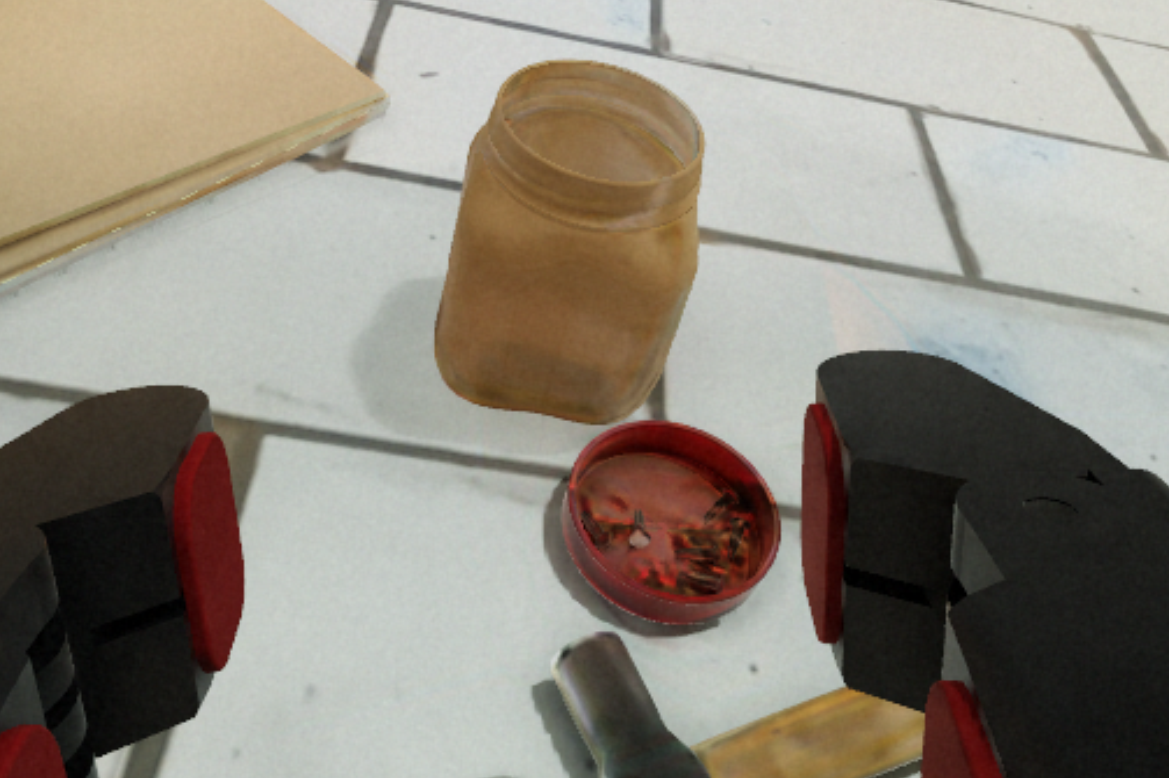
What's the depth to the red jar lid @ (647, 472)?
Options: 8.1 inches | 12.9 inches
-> 12.9 inches
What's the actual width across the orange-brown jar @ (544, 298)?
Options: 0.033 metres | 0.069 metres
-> 0.069 metres
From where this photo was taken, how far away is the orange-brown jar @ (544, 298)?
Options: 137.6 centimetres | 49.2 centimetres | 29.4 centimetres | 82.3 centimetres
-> 29.4 centimetres
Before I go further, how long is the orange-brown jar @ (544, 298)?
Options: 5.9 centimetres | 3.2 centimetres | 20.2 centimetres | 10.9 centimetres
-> 10.9 centimetres
